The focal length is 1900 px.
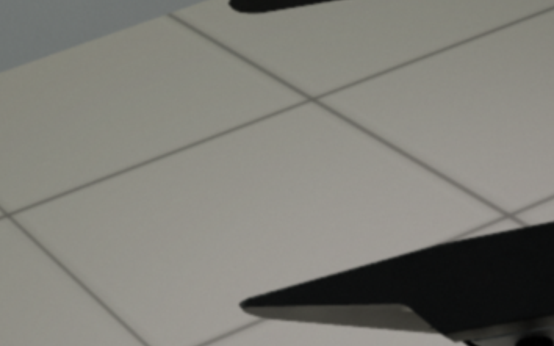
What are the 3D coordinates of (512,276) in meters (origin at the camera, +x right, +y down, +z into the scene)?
(0.031, 0.013, 0.247)

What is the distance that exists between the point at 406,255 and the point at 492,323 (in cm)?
1.7

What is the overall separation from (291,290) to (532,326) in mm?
37

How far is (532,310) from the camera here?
0.800 feet

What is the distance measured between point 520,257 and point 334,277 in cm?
2.9

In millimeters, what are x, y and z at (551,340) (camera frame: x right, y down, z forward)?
(36, 22, 252)

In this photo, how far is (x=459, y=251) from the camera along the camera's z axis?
0.251 m

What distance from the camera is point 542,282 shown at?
244 mm

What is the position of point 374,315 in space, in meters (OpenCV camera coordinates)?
(0.014, 0.020, 0.264)

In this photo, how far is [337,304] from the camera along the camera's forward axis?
261 millimetres

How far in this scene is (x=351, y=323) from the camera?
10.71 inches

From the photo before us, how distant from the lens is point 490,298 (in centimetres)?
24.7

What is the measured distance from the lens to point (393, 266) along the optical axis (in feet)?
0.843

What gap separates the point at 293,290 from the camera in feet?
0.876

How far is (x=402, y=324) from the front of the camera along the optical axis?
0.268 metres

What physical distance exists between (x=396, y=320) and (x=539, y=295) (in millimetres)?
27
